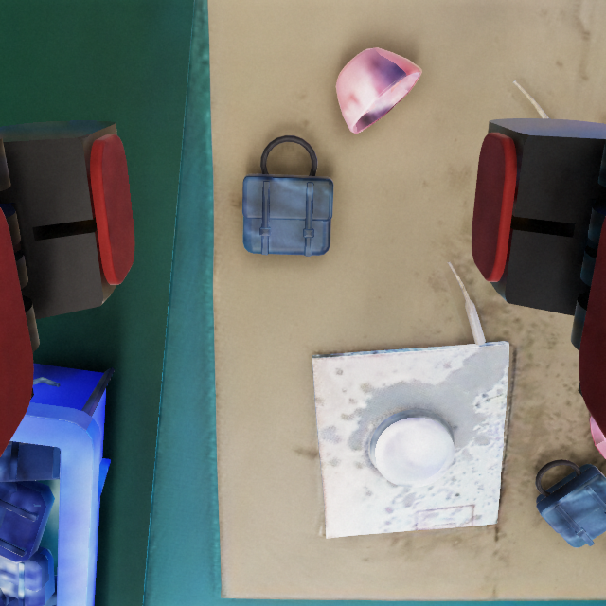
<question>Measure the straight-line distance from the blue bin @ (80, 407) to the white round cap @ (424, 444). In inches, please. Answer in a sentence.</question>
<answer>The straight-line distance between the blue bin @ (80, 407) and the white round cap @ (424, 444) is 7.2 inches.</answer>
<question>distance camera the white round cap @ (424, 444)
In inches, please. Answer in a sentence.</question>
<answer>Measured from the camera, the white round cap @ (424, 444) is 12.7 inches away.</answer>
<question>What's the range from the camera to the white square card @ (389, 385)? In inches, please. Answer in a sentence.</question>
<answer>Along the camera's viewing axis, the white square card @ (389, 385) is 12.6 inches out.</answer>
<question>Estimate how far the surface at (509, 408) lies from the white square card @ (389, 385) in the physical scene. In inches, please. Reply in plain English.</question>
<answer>Straight-line distance, the white square card @ (389, 385) to the surface at (509, 408): 2.8 inches.</answer>
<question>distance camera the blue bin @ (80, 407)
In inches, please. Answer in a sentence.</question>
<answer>The z-distance from the camera to the blue bin @ (80, 407) is 12.2 inches.</answer>
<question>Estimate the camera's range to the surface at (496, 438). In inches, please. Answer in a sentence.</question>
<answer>The depth of the surface at (496, 438) is 13.1 inches.</answer>
